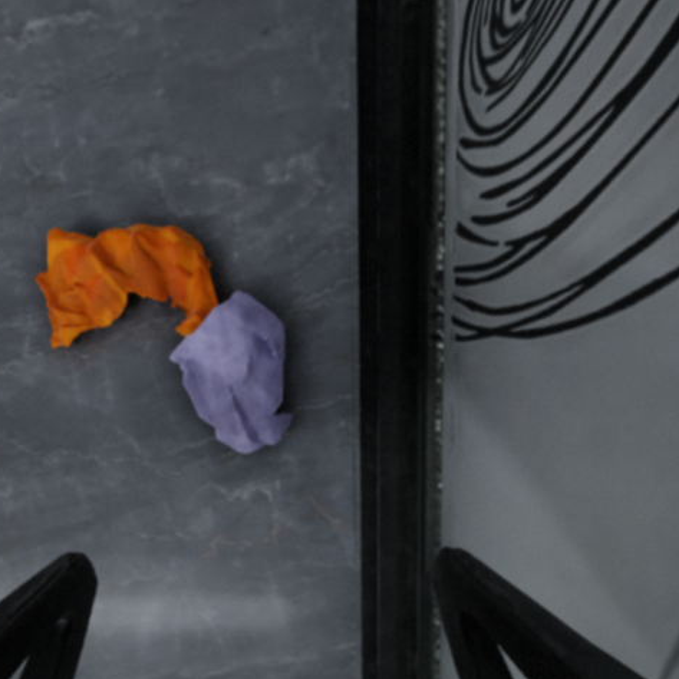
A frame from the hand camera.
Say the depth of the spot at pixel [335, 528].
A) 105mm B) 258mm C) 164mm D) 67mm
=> C
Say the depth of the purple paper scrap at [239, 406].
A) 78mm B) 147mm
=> B
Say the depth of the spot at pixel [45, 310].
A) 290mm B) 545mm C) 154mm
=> C
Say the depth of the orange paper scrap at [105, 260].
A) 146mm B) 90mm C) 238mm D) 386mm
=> A
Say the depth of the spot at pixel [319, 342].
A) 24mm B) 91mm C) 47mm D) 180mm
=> D
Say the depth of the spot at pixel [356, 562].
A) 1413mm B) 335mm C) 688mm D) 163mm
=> D
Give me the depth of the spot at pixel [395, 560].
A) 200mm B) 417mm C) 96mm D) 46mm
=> A
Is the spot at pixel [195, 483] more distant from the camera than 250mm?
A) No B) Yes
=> A
